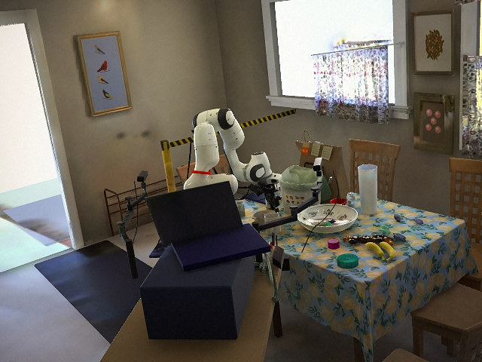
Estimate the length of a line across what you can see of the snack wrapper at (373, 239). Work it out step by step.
Physical size ≈ 25.4 cm
Edges: (342, 239), (393, 240)
Size in pixels = sqrt((393 - 342)^2 + (240 - 239)^2) = 51 px
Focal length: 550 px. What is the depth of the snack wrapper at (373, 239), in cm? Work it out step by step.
Distance = focal length * physical size / size in pixels = 550 * 25.4 / 51 = 273.9 cm
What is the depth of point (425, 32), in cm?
370.6
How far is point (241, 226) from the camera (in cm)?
237.7
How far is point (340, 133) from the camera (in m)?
4.62
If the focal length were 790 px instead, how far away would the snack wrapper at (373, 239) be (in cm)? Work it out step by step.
Distance = focal length * physical size / size in pixels = 790 * 25.4 / 51 = 393.5 cm
